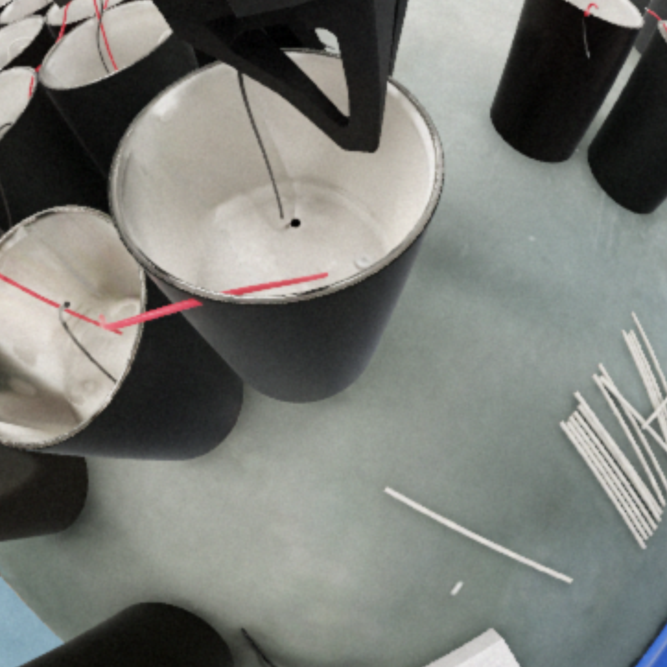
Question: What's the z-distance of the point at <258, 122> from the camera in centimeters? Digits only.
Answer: 15

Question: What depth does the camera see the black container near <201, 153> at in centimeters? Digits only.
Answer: 14

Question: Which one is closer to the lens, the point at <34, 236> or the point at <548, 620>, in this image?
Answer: point at <34, 236>

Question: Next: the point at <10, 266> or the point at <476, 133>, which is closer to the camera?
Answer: point at <10, 266>

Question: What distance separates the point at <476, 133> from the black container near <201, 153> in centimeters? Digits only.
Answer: 29

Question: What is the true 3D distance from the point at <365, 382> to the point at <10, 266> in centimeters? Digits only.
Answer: 22

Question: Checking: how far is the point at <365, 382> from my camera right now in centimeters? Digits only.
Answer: 27

